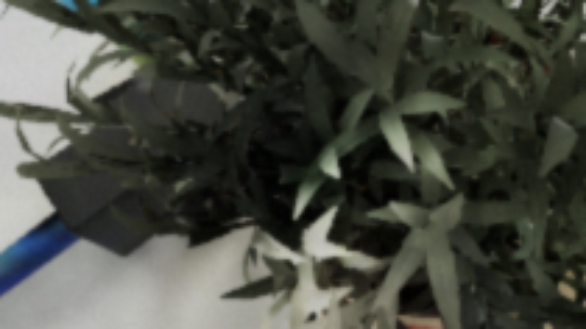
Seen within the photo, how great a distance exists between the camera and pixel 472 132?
0.07 meters

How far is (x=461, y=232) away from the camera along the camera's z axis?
6.2 cm

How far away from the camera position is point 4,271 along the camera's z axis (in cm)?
24.5

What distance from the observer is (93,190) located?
23.2cm

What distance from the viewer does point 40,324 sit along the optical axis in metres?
0.26

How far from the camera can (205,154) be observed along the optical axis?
2.80 inches

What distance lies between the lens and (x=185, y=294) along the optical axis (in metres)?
0.25

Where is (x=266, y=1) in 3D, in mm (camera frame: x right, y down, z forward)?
(-2, -24, 60)

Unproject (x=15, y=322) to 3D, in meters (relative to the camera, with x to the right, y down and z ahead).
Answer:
(-0.120, 0.070, 0.263)

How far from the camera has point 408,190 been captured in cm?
7.6

